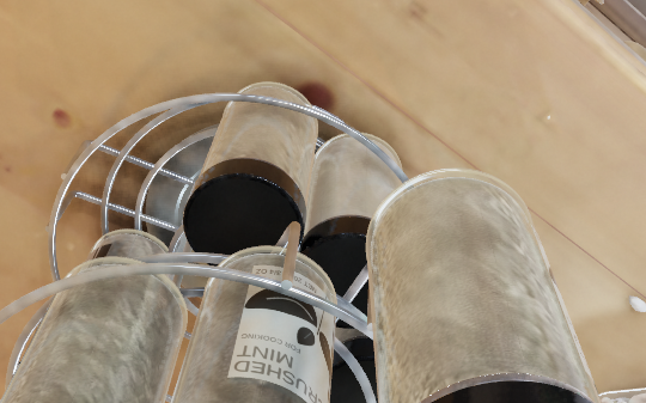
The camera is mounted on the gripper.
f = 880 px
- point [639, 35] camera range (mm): 1155
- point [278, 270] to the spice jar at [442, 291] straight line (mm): 98
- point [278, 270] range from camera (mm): 266
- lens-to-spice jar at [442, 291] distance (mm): 175
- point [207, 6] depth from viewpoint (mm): 393
